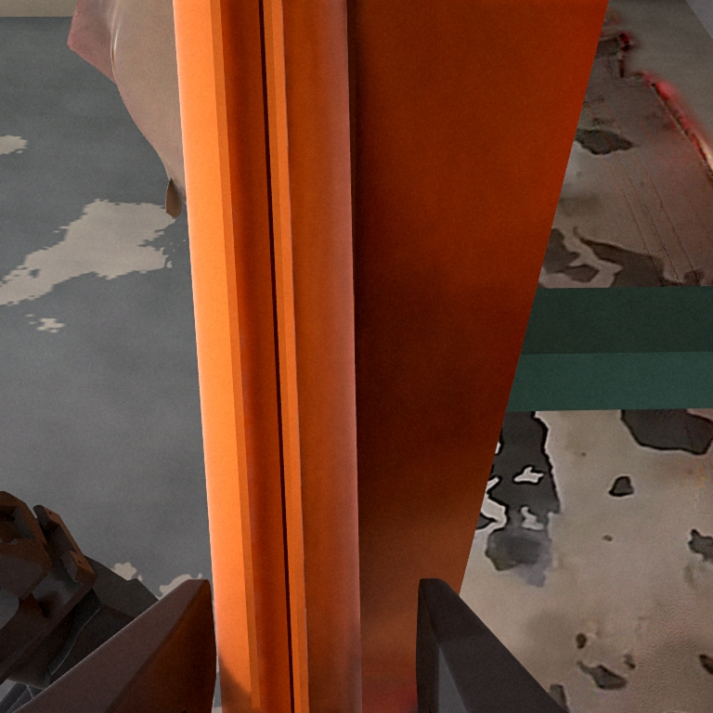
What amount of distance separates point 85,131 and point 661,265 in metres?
1.11

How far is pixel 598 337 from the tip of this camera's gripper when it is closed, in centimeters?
29.6

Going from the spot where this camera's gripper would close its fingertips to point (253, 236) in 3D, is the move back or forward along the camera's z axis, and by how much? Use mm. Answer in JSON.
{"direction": "back", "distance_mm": 21}

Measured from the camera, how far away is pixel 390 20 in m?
0.07

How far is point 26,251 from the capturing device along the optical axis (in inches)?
48.73

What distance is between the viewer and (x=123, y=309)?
1.15m

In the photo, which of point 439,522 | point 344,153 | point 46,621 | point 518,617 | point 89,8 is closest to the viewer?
point 344,153

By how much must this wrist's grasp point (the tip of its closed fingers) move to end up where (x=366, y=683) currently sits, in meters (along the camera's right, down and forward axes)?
(0.008, 0.052, 0.099)

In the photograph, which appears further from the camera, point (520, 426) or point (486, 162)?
point (520, 426)

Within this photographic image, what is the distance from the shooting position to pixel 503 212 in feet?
0.27

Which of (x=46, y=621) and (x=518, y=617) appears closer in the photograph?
(x=46, y=621)

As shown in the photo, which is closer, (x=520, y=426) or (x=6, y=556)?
(x=6, y=556)

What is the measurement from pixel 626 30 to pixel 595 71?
0.707 feet

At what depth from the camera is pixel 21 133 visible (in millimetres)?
1469

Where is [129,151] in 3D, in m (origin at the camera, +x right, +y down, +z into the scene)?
(-0.438, -0.395, 1.429)

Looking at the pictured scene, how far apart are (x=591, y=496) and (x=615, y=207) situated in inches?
23.46

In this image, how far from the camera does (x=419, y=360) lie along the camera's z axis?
98 millimetres

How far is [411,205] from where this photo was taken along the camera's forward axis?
0.262 feet

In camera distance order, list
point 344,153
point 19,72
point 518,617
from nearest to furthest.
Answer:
point 344,153 < point 518,617 < point 19,72

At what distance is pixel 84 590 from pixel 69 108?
139.0 cm

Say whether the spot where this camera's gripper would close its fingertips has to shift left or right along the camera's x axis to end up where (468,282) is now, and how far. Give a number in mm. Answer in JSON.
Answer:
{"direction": "right", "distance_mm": 18}

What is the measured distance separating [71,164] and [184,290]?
0.43 meters

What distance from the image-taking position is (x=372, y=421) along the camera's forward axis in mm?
108

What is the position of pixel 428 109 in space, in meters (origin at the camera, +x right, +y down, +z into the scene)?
(0.007, -0.024, 0.071)

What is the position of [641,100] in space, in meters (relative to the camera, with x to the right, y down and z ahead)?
(0.578, -0.520, 1.507)

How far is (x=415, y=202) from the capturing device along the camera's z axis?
3.13 inches

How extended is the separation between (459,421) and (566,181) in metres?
1.33
